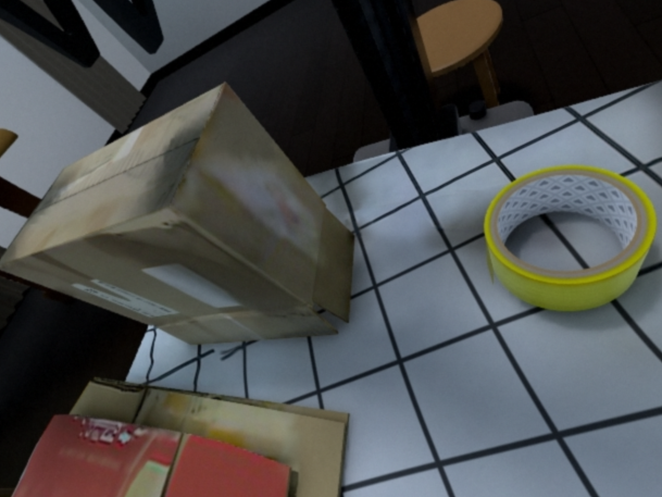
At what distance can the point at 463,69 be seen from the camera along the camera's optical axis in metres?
1.24

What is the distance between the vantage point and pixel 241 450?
0.881 ft

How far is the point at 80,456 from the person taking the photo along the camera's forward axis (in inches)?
13.70

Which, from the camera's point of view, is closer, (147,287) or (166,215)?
(166,215)

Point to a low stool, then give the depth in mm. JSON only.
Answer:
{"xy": [456, 26], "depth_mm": 840}

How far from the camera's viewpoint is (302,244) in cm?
27.1

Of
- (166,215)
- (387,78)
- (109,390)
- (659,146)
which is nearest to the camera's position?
(166,215)

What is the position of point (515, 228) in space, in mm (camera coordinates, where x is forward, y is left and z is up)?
(275, -155, 16)

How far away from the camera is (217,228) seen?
0.19 m

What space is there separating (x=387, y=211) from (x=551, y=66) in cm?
108.1

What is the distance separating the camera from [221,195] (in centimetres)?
20.0

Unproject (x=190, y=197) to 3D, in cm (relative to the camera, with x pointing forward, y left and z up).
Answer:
(17.9, 7.5, 2.7)

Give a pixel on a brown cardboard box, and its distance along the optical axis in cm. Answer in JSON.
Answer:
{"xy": [236, 266], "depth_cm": 22.0}

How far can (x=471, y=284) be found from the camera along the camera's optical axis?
0.886ft

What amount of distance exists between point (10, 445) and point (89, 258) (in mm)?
1857

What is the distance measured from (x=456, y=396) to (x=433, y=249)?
0.12m

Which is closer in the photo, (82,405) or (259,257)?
(259,257)

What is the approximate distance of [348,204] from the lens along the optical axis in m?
0.39

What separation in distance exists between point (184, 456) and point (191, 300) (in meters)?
0.14
